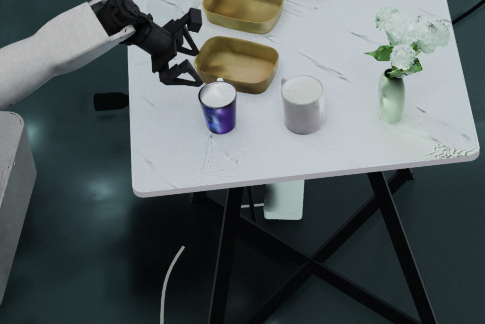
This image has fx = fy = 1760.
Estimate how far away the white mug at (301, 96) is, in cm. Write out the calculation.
True size ~ 12.2 cm
Opposite edges: (300, 74), (305, 134)
Size in pixels = sqrt((305 - 300)**2 + (134 - 74)**2) = 60 px
Depth = focal length * true size / size in pixels = 1760 * 12.2 / 60 = 357.9 cm
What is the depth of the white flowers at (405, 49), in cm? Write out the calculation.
True size ~ 12.2 cm
Opposite edges: (401, 77), (412, 15)
Size in pixels = sqrt((412 - 401)**2 + (77 - 15)**2) = 63 px
Depth = focal length * true size / size in pixels = 1760 * 12.2 / 63 = 340.8 cm
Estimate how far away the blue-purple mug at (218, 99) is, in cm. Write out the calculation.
True size ~ 10.9 cm
Opposite edges: (213, 81), (228, 132)
Size in pixels = sqrt((228 - 213)**2 + (132 - 81)**2) = 53 px
Depth = focal length * true size / size in pixels = 1760 * 10.9 / 53 = 362.0 cm
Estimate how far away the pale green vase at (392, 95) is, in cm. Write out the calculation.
True size ~ 5.5 cm
Opposite edges: (378, 95), (405, 95)
Size in pixels = 405 - 378 = 27 px
Depth = focal length * true size / size in pixels = 1760 * 5.5 / 27 = 358.5 cm
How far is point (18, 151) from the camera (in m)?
4.336
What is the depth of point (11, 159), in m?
4.295
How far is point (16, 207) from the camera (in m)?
4.333
